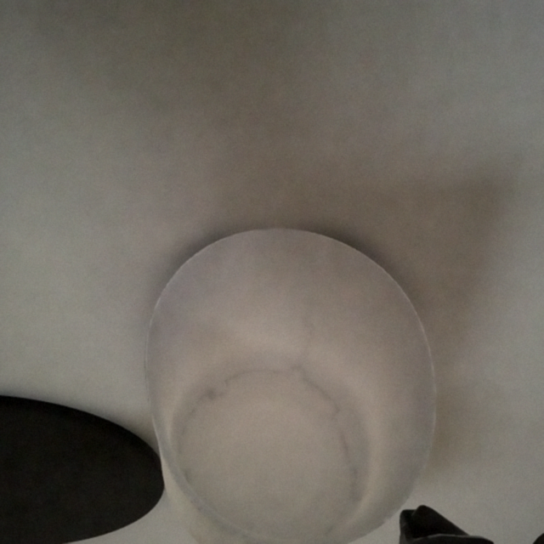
<question>How much reach is still needed along the approach axis to get level with the white cup? I need it in inches. Number only.</question>
<answer>2.1</answer>
<question>I need to point straight at the point at 365,104. How much left/right, how much up/down? I need it in inches.</question>
<answer>right: 0.3, up: 2.8</answer>
<question>Work out how far the gripper fingertips are from the point at 483,404. I need it in inches. Number only.</question>
<answer>4.3</answer>
<question>In the wrist camera's image, what's the vertical gap between the point at 108,537 and the gripper's pointing direction? I need it in inches.</question>
<answer>down: 5.4</answer>
<question>Is the point at 365,104 beyond where the jaws end up after a 0.67in advance along their pointing direction? Answer yes or no.</question>
<answer>Yes.</answer>
